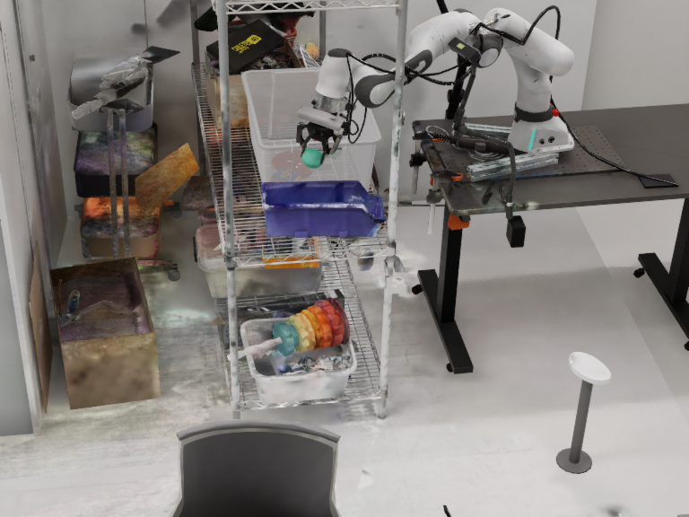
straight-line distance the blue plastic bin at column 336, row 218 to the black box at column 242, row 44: 0.9 metres.
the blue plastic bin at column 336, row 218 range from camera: 3.9 metres.
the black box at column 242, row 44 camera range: 4.5 metres.
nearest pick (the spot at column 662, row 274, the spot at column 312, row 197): The spot at column 312, row 197.
